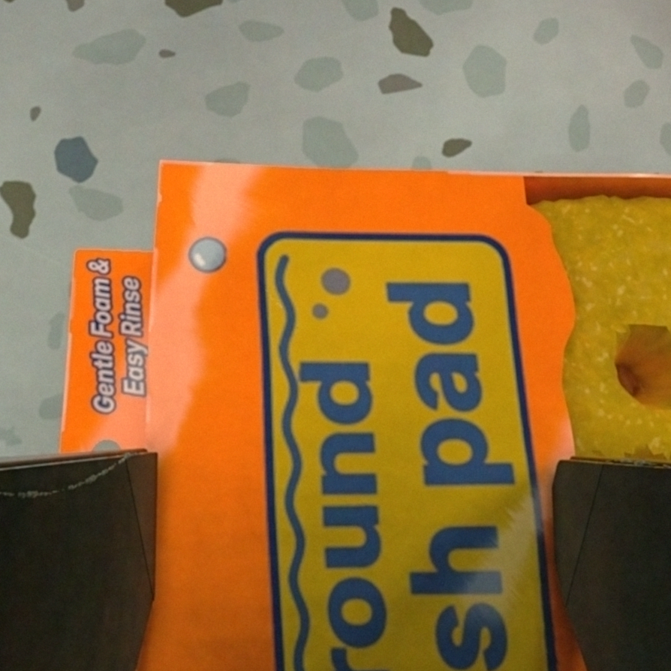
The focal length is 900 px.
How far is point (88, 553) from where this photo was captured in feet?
0.28

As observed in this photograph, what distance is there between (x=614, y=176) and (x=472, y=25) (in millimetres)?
181

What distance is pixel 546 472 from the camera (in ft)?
0.40

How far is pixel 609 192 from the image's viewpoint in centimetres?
14.1

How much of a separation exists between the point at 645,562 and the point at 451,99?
222 millimetres

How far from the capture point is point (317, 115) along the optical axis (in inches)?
11.12

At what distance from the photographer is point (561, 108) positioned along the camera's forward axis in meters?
0.29

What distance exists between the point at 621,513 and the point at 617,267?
0.05 metres

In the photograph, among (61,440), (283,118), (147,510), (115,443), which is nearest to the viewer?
(147,510)

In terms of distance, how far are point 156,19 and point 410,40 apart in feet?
0.27

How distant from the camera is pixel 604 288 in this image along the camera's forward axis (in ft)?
0.43

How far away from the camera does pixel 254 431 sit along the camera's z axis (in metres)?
0.12

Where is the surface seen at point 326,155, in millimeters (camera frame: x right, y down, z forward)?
(-3, -56, 278)

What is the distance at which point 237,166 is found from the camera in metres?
0.13

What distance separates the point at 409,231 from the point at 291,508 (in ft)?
0.14

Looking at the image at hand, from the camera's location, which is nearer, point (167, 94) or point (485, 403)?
point (485, 403)

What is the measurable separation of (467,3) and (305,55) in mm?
59

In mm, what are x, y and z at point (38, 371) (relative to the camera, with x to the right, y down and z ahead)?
(-83, 10, 250)

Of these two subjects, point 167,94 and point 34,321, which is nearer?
point 34,321

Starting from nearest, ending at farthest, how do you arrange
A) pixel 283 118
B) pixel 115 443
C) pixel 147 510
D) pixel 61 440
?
pixel 147 510
pixel 61 440
pixel 115 443
pixel 283 118

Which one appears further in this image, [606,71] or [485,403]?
[606,71]

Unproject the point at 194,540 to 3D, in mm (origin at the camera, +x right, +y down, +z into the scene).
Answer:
(-18, 26, 116)

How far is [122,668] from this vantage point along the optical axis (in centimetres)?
9.9
